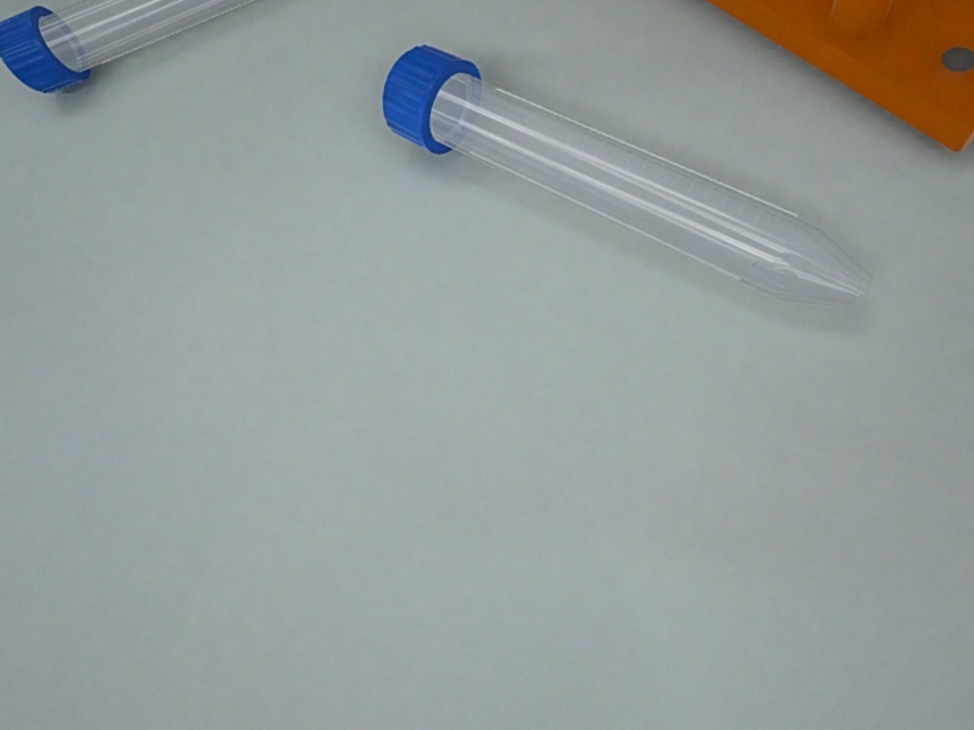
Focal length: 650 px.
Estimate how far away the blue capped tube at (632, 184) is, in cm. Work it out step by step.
True size ≈ 9.0 cm
Edges: (437, 93), (865, 294)
Size in the image = √((865 − 437)² + (294 − 93)²) = 473 px
Distance = focal length × true size / size in the image = 650 × 9.0 / 473 = 12.4 cm
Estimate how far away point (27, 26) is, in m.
0.178
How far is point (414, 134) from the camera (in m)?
0.143
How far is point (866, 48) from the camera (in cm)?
12.8
